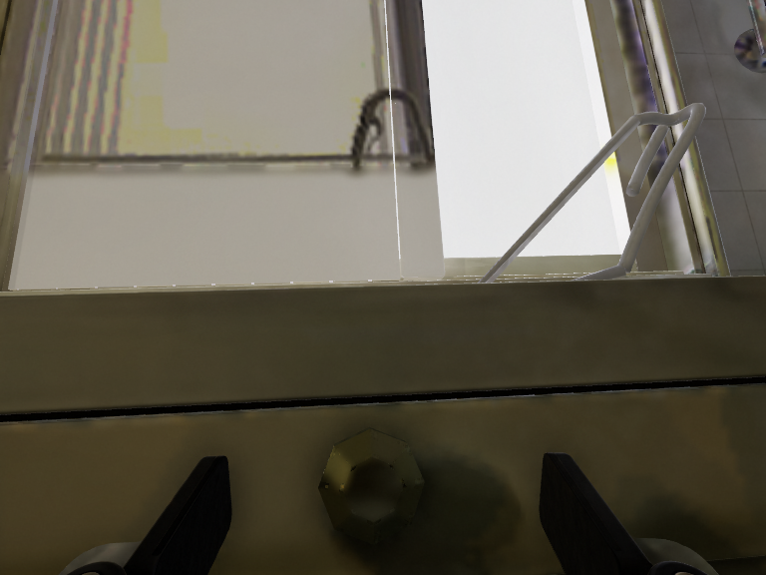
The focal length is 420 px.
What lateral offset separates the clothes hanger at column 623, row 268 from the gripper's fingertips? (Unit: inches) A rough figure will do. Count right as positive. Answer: 6
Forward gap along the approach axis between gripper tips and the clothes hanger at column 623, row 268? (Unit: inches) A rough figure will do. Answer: 5
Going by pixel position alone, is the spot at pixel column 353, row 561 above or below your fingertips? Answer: below
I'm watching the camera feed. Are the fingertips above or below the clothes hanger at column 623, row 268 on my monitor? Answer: below
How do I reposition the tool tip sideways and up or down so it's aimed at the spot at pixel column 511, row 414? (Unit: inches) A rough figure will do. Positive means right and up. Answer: (2, 0)
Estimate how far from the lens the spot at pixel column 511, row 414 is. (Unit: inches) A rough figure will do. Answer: 6
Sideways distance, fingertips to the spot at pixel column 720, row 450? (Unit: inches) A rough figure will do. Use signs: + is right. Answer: 5
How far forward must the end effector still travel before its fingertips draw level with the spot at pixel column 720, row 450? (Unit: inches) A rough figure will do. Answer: 1
